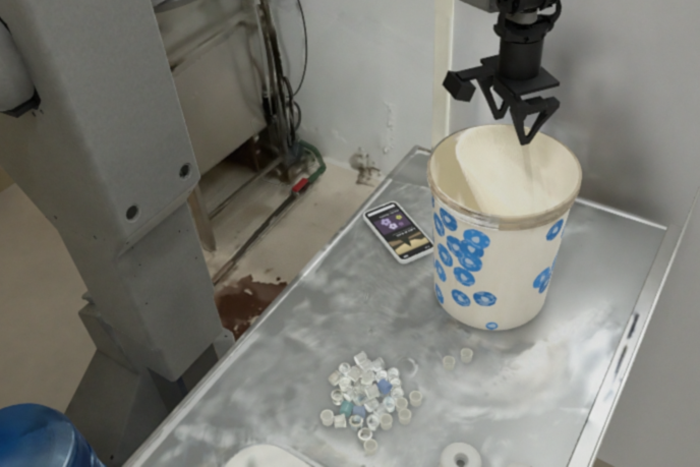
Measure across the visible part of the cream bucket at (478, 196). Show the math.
Actual span ≈ 34.3 cm
Opposite edges: (504, 124), (504, 329)
Span in pixels = 329 − 124 = 205 px
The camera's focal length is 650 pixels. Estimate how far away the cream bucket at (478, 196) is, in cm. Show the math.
Depth = focal length × actual span / span in pixels = 650 × 34.3 / 205 = 108.8 cm
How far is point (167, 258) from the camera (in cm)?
123.5
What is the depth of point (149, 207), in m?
1.063
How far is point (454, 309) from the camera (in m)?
1.119
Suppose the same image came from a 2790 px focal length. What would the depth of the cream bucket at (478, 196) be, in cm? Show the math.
Depth = focal length × actual span / span in pixels = 2790 × 34.3 / 205 = 466.8 cm
